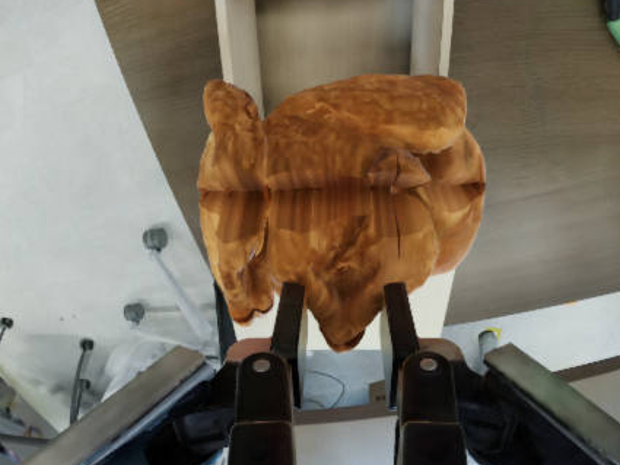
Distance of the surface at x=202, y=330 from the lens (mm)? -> 1328 mm.
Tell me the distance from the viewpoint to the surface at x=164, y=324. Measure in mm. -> 1575 mm.
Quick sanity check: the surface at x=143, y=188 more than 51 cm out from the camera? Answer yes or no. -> Yes.
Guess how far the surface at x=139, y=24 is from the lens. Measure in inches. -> 11.4 in.
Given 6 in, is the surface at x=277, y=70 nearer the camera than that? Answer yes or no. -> No.
